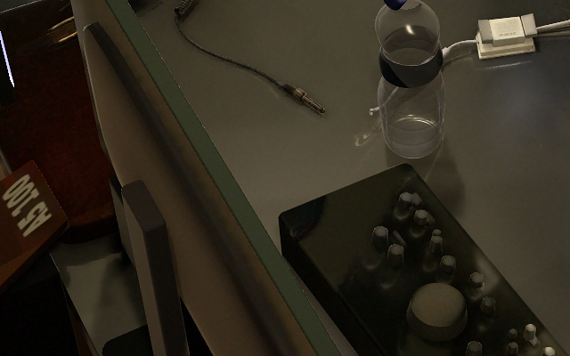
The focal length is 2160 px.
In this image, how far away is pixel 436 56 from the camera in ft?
6.803

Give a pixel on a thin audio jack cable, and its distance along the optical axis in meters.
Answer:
(301,96), 2.233 meters

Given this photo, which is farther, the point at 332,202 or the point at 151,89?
the point at 332,202

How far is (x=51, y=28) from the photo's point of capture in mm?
2245

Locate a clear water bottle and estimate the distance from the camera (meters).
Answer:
[400, 93], 2.103 meters

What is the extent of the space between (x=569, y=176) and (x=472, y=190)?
0.323ft

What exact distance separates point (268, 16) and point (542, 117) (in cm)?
32.2

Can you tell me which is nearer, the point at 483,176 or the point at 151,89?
the point at 151,89

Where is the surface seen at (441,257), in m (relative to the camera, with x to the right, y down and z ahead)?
(0.149, 0.076, 2.049)

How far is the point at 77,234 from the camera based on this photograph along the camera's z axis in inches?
83.38

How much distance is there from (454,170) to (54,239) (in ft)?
1.344

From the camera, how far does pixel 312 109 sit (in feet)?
7.329

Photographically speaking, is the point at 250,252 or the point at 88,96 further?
the point at 88,96

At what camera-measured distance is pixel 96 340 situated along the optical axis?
207.4 centimetres

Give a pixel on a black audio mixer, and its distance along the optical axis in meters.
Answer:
(394,280), 2.029 meters

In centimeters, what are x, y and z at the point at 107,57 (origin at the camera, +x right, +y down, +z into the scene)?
(-14.7, -10.0, 178.2)

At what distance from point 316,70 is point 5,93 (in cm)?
33.5

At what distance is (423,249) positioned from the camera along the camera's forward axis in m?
2.055

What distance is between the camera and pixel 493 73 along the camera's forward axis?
2.248 meters

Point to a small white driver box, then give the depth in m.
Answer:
(517, 36), 2.249 m

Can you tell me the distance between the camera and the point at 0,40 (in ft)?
6.851
